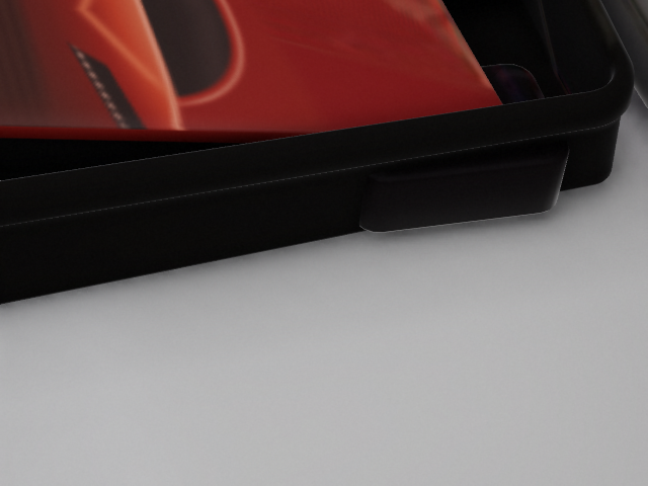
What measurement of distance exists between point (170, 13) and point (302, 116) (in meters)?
0.09

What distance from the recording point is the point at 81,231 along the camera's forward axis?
724 mm

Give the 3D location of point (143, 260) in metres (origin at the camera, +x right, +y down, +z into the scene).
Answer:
(-0.082, 0.008, 0.750)

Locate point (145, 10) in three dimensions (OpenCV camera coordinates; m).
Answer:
(-0.083, -0.108, 0.774)

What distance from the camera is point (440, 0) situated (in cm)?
80.3

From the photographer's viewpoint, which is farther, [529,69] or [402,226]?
[529,69]

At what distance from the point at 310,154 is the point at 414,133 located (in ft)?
0.16

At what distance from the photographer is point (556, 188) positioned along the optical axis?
776 mm

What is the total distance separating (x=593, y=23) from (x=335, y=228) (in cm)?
15.5

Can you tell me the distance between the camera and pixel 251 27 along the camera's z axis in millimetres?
775

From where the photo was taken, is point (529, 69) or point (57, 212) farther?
point (529, 69)

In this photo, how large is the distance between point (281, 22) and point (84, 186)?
139 millimetres

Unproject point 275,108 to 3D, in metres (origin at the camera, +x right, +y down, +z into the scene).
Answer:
(-0.022, -0.060, 0.744)

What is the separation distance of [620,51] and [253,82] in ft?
0.55

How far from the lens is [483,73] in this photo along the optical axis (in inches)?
30.47

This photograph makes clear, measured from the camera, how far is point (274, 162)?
0.72 metres

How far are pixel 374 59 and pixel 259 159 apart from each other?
91 mm

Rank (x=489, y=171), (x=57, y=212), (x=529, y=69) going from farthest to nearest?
(x=529, y=69)
(x=489, y=171)
(x=57, y=212)

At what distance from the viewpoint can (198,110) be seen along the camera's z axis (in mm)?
738

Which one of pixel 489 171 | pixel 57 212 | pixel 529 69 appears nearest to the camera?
pixel 57 212

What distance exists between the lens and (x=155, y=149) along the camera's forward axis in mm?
767

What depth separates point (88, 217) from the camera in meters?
0.72

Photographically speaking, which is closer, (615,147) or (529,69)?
(615,147)
